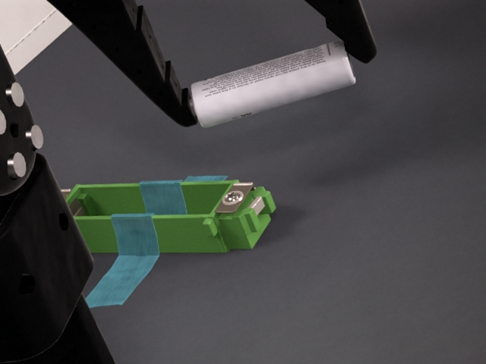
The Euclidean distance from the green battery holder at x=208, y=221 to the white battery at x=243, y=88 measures four centimetres.
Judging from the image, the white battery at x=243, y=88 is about five centimetres long.
